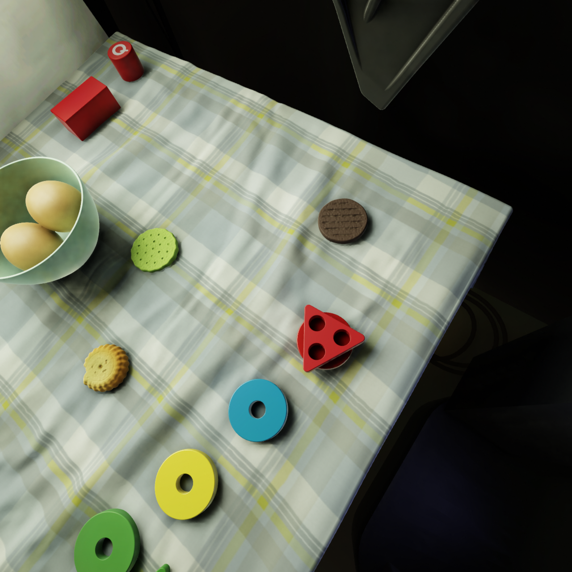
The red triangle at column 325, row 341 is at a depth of 26.9 cm.
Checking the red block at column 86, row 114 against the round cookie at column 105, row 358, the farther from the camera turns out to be the red block.
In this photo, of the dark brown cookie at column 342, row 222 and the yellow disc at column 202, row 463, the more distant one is the dark brown cookie.
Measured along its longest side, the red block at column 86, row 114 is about 6.2 cm.
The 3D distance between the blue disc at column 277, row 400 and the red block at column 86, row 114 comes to 36.1 cm.
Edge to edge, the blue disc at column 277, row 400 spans 4.6 cm.
